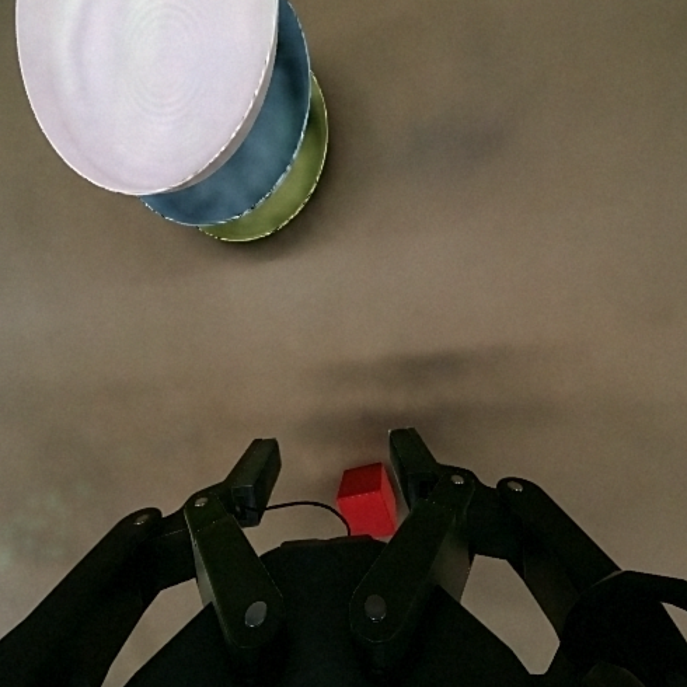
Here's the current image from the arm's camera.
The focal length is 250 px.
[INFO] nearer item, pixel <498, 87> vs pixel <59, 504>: Pixel <498, 87>
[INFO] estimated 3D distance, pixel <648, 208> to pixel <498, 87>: 0.166 m
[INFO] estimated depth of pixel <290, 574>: 0.067 m
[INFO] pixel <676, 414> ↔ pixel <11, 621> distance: 1.105 m
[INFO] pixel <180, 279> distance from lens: 0.304 m
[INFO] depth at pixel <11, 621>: 0.468 m
